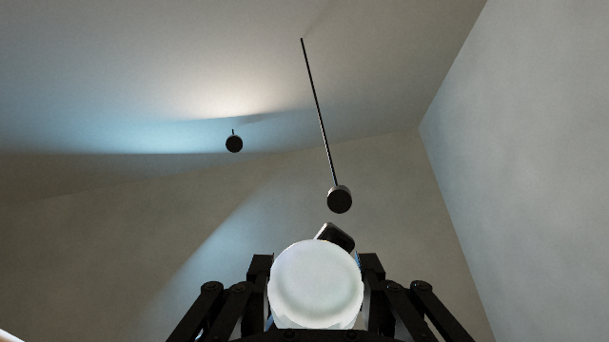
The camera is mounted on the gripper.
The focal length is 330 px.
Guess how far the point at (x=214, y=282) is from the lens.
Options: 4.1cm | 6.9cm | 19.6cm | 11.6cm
11.6cm
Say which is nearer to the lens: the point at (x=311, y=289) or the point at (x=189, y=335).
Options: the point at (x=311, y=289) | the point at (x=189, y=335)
the point at (x=189, y=335)
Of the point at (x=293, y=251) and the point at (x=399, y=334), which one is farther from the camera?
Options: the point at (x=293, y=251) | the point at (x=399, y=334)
the point at (x=293, y=251)
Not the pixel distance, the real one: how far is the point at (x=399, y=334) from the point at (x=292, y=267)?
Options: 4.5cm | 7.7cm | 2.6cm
4.5cm
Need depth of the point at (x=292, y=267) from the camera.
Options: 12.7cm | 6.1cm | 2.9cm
12.7cm
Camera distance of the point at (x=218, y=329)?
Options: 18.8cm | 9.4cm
9.4cm
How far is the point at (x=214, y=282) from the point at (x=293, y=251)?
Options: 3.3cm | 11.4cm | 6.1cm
3.3cm
